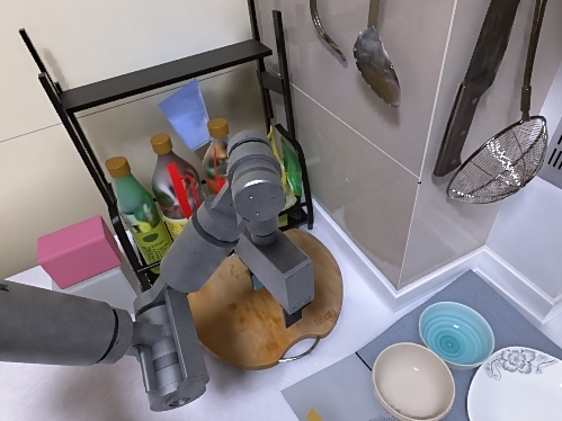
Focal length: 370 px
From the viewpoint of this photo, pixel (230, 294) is 79 cm away.
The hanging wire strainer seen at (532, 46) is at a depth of 42 cm.
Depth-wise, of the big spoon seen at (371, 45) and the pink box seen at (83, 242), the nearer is the big spoon.
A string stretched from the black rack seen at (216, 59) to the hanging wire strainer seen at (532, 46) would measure 52 cm.
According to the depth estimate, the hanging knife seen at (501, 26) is 40 cm from the camera.
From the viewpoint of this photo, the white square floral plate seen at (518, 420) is 58 cm away.
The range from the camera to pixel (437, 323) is 70 cm.
